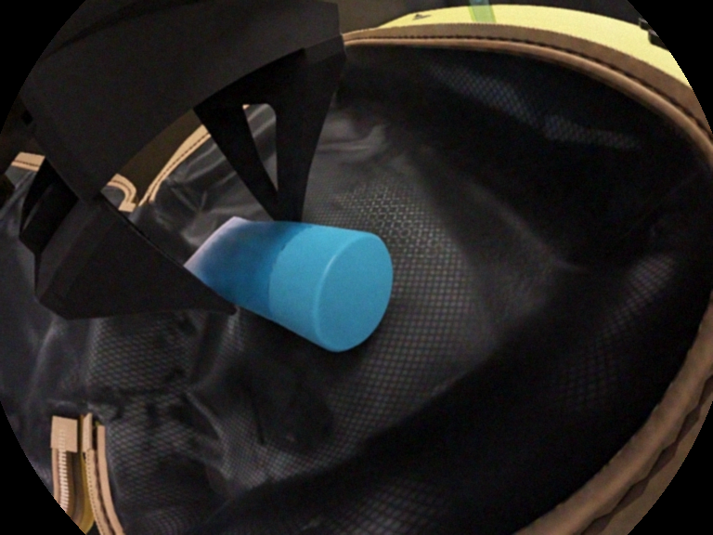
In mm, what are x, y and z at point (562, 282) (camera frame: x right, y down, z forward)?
(70, 5, 70)

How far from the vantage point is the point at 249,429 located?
0.09 m

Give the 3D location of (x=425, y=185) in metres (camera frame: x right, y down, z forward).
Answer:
(0.034, -0.040, 0.120)

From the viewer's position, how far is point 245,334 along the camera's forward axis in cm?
11.7

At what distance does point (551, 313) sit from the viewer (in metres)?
0.07

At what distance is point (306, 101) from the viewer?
56mm

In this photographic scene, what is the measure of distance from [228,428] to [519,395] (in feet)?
0.38

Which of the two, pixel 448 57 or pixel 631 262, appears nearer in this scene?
pixel 631 262

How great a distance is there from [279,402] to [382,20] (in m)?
0.93

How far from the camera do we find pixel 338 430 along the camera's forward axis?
0.255 ft

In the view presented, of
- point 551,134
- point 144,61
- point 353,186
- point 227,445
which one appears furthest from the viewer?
point 353,186

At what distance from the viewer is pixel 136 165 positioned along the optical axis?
1.159 ft

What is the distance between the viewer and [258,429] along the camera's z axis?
0.09 m

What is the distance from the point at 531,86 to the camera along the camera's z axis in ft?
0.21

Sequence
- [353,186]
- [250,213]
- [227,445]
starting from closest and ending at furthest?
[227,445] < [353,186] < [250,213]

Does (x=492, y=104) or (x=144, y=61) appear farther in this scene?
(x=492, y=104)

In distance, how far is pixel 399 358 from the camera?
0.274 ft

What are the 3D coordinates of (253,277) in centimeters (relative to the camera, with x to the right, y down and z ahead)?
(-3.1, 0.3, 7.5)

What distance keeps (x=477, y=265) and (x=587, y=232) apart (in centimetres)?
4.7

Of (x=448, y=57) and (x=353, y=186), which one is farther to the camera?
(x=353, y=186)

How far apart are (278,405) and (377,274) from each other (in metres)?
0.07

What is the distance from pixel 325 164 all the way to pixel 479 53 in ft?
0.39

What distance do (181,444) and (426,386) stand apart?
110 mm
